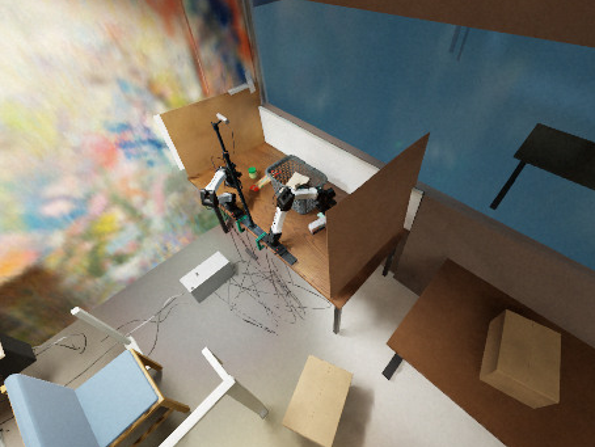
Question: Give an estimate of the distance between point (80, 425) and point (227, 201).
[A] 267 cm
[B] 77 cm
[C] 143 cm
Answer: [C]

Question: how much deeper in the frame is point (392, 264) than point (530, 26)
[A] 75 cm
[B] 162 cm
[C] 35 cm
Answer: [B]

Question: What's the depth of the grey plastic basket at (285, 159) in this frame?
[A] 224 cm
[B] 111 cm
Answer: [A]

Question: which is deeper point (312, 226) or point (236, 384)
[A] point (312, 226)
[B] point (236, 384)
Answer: [A]

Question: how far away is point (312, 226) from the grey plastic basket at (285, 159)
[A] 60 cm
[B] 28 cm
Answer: [A]

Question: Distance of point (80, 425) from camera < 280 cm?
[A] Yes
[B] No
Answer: [A]

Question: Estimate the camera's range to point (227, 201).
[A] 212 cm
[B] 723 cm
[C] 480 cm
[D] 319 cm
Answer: [A]

